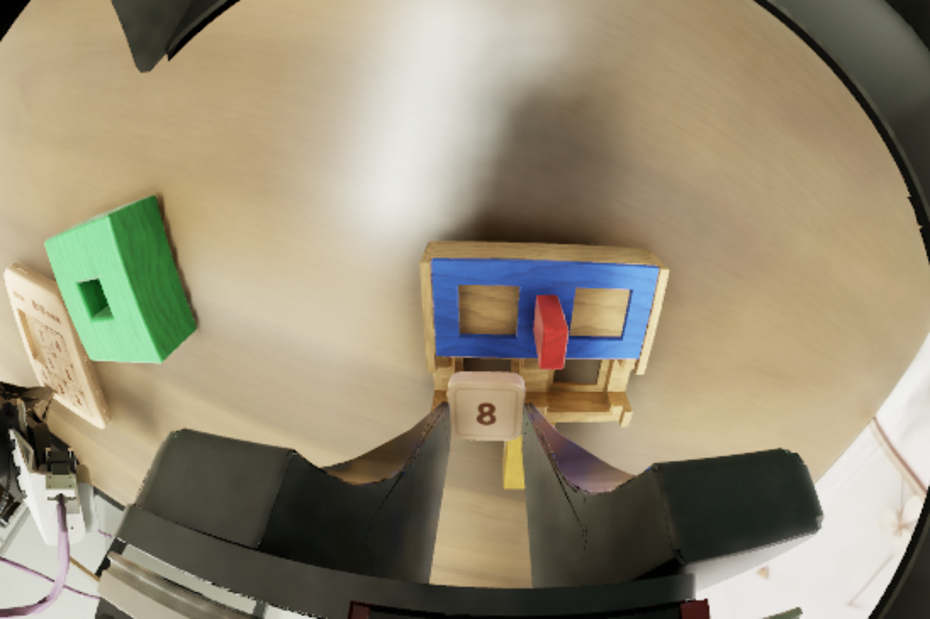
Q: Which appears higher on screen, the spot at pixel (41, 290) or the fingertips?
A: the spot at pixel (41, 290)
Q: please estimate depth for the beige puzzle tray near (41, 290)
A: 6.1 in
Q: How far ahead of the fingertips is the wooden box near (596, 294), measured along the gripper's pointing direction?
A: 1.1 in
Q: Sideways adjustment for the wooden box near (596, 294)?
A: right: 1.6 in
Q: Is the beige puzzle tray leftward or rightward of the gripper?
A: left
